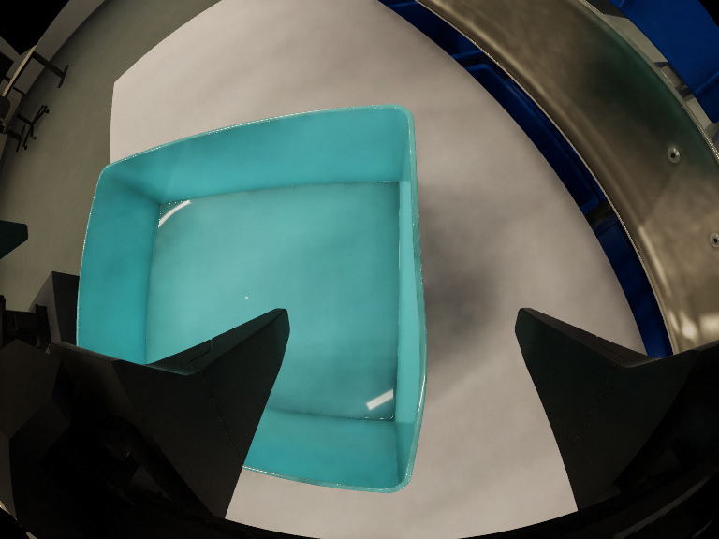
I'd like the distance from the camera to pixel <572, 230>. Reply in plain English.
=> The distance between the lens and pixel <572, 230> is 0.225 m.
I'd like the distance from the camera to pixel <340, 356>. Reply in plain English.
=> The distance between the lens and pixel <340, 356> is 0.240 m.
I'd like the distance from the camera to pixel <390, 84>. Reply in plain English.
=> The distance between the lens and pixel <390, 84> is 0.276 m.
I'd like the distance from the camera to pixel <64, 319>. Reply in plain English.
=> The distance between the lens and pixel <64, 319> is 0.273 m.
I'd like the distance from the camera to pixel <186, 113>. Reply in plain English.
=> The distance between the lens and pixel <186, 113> is 0.322 m.
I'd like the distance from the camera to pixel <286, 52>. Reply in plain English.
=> The distance between the lens and pixel <286, 52> is 0.310 m.
